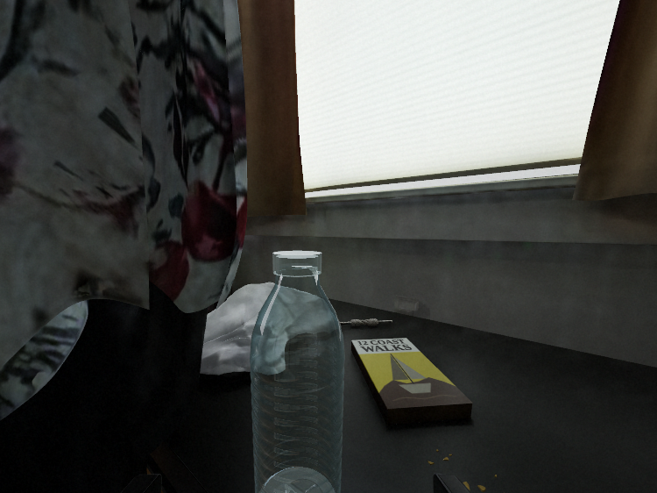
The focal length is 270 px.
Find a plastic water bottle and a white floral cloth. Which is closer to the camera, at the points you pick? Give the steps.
Plastic water bottle: pixel (301, 411), depth: about 14.8 cm
White floral cloth: pixel (36, 113), depth: about 10.9 cm
Compare the depths: 10.9 < 14.8
Answer: white floral cloth
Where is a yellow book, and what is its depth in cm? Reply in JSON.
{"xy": [407, 374], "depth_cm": 36.5}
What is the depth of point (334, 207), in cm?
111.0
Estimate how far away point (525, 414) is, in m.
0.32
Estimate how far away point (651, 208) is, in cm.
60.2
